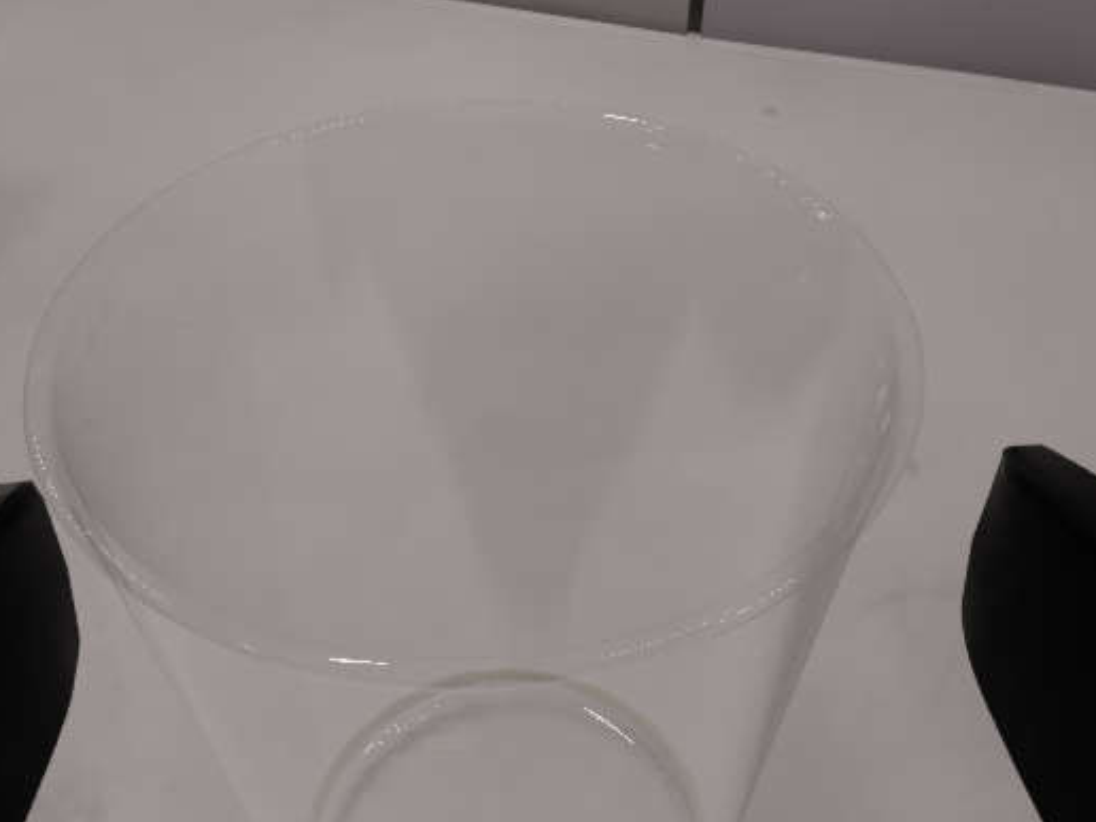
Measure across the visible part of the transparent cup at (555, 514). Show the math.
Real size ≈ 6.9 cm
Edges: (193, 728), (909, 306)
Apparent size = sqrt((909 - 193)^2 + (728 - 306)^2) = 831 px
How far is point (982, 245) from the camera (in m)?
0.28
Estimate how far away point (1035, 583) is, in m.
0.11
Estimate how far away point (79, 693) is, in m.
0.19
